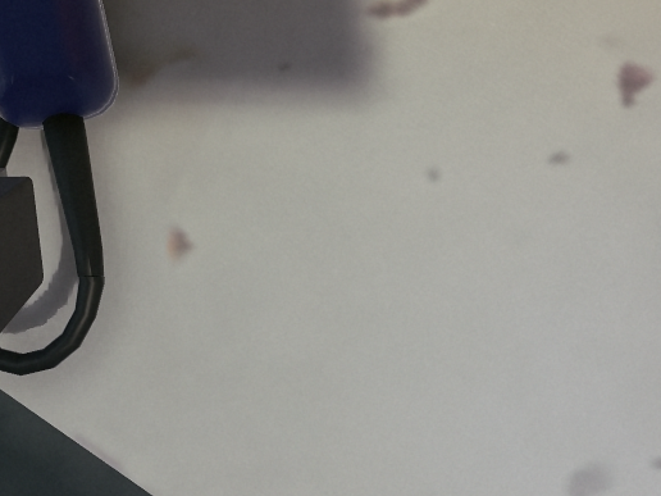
Which would the camera see as farther away: the blue hot glue gun at (42, 12) or the spot at (16, 255)?
The blue hot glue gun at (42, 12)
Who is nearer to the camera, the black glue gun cord at (89, 258) or the spot at (23, 273)?
The spot at (23, 273)
Give me the depth of the spot at (73, 240). Use inches. A rough figure will do.
Roughly 7 inches
